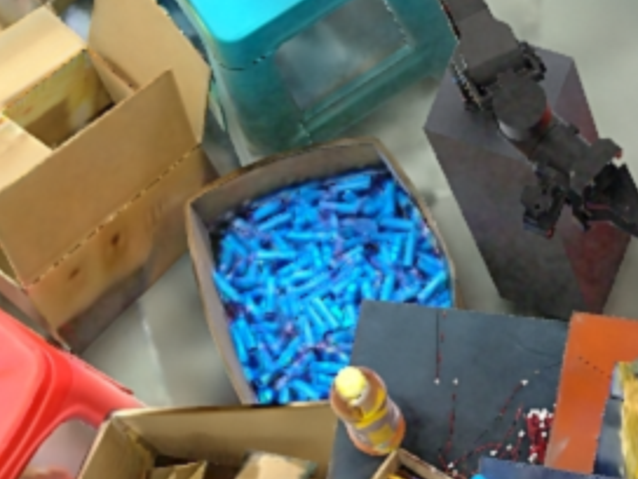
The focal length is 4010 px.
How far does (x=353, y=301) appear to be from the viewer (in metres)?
5.281

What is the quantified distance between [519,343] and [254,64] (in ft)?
2.350

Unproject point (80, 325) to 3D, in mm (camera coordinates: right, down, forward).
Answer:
(-325, 117, 5490)

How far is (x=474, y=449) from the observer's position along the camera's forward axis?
466.5 centimetres

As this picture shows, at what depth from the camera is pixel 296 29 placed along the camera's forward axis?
5215 mm

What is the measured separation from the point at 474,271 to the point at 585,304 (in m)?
0.227

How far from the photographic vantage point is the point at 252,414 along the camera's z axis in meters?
5.029

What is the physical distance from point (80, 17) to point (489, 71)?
59.00 inches

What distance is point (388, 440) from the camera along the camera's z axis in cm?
463.9

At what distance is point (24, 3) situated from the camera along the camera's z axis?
5.733m

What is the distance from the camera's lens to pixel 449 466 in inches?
183.51

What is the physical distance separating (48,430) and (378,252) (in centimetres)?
51.5

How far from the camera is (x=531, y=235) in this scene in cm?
509.0

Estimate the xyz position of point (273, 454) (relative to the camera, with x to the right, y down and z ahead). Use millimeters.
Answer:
(-59, 275, 5146)
